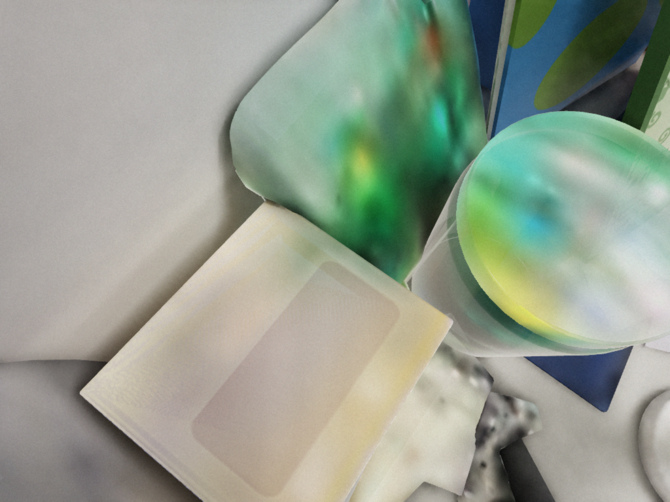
Tell me the distance from the viewpoint to point (284, 398). Use a full sentence.

The range from the camera to point (284, 398) is 13.5 cm.

Judging by depth only, is the mottled grey scrap at pixel (509, 418) nearer to the viewer than the cream box at pixel (320, 380)? Yes or no?

no

Seen from the camera, which is farther off, point (445, 200) or point (410, 364)? Use a full sentence.

Between point (445, 200) and point (410, 364), the greater distance from the camera belongs to point (445, 200).

How far does point (165, 487) lie from the point of view of this shot? Use a full sentence.

In camera coordinates, point (165, 487) has a depth of 13.9 cm.

How far off is point (284, 398) from point (584, 42)? Use a full sentence.

Taking depth into account, point (584, 42) and point (284, 398) are 24.6 cm apart.

How far is it from the cream box at pixel (320, 380) over to the mottled grey scrap at pixel (509, 418)? Use a full sentence.

The distance from the cream box at pixel (320, 380) to the mottled grey scrap at pixel (509, 418) is 14.2 cm.

What's the additional depth of point (584, 42) compared with point (280, 405)? Use a full sentence.

The range offset of point (584, 42) beyond point (280, 405) is 9.8 cm.

